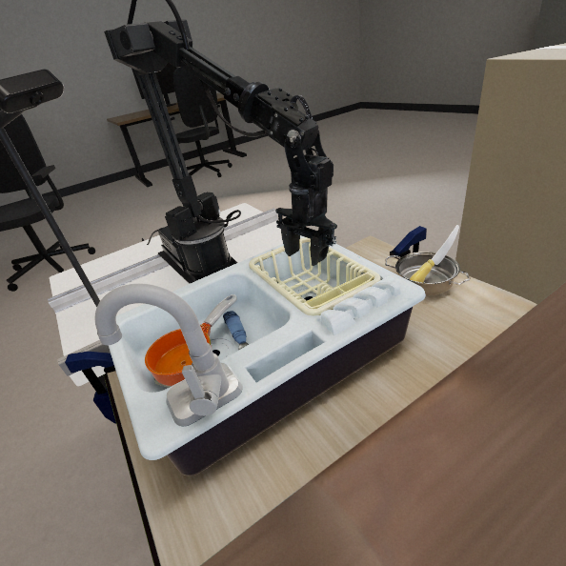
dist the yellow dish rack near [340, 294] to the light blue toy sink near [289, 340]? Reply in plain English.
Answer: Roughly 10.3 cm.
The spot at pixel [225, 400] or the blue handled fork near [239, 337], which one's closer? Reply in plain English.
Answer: The spot at pixel [225, 400], I think.
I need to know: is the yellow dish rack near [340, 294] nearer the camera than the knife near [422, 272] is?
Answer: yes
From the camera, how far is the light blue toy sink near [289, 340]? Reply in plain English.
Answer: The camera is 42.4 cm from the light blue toy sink near [289, 340].
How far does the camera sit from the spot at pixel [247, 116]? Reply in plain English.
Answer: Maybe 44.4 cm.
